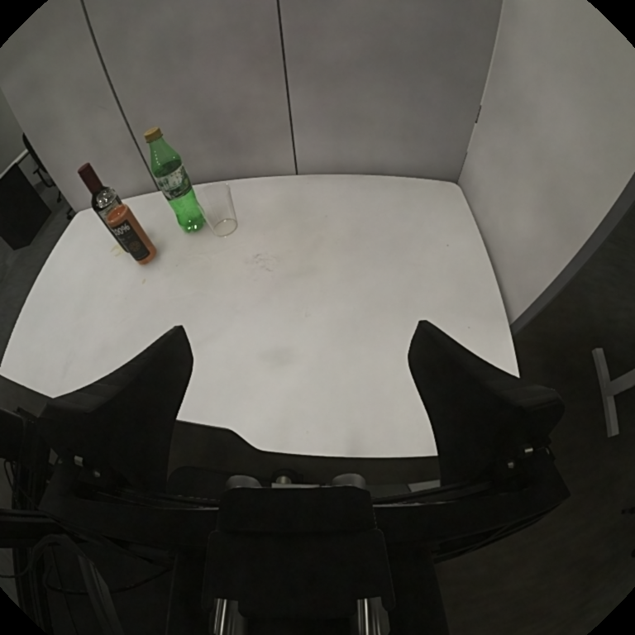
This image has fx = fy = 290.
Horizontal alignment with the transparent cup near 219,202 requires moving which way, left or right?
left
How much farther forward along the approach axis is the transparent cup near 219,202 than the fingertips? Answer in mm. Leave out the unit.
415
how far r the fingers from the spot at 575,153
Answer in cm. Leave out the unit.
41.7
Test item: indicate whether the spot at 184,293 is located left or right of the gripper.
left
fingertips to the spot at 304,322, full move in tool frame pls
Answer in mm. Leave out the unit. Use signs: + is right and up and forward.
[3, -162, 274]
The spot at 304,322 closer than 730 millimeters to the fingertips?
yes
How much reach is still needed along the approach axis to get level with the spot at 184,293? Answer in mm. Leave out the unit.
351
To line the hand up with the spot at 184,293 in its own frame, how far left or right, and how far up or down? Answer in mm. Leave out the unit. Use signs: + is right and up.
[-216, -141]
